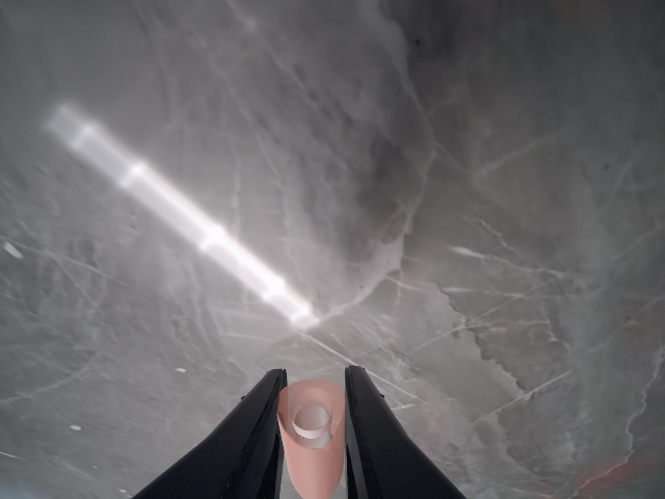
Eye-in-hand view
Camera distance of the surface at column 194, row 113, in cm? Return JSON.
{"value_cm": 8.5}
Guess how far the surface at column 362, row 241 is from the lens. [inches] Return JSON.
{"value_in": 4.2}
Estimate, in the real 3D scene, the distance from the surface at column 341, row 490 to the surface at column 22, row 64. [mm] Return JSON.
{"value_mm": 237}
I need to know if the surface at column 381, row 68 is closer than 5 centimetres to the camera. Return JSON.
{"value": false}
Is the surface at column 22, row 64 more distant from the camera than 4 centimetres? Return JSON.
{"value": true}
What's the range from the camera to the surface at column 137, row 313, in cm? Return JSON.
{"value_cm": 12.3}
